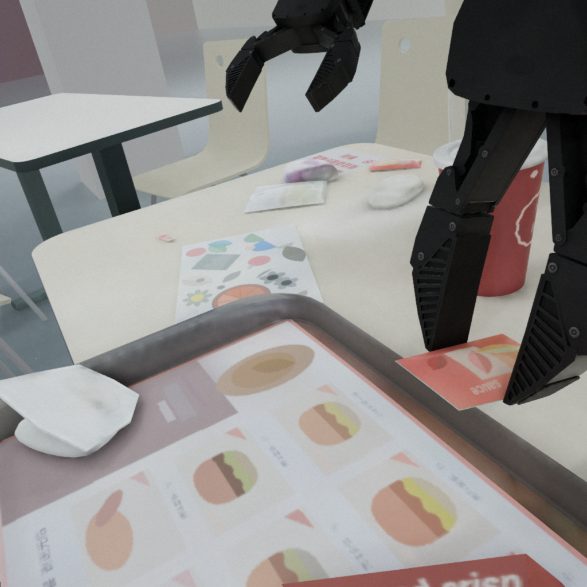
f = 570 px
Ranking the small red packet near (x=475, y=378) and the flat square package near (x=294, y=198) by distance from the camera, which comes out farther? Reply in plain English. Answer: The flat square package lies farther out.
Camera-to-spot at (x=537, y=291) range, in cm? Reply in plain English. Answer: That's 24.6 centimetres.
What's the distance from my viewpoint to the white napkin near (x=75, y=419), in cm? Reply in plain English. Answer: Close to 39.5 centimetres.
